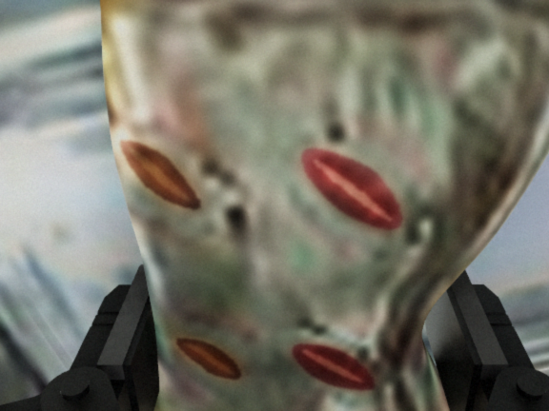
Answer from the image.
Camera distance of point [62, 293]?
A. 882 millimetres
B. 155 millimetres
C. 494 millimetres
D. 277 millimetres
B
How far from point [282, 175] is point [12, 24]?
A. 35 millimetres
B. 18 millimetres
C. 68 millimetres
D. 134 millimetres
C
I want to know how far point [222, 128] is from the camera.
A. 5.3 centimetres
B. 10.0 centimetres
B
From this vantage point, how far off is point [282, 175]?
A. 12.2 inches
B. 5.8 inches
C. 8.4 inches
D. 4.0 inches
D
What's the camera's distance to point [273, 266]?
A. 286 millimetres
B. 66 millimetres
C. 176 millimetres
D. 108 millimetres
D
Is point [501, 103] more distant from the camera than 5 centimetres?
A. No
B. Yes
B
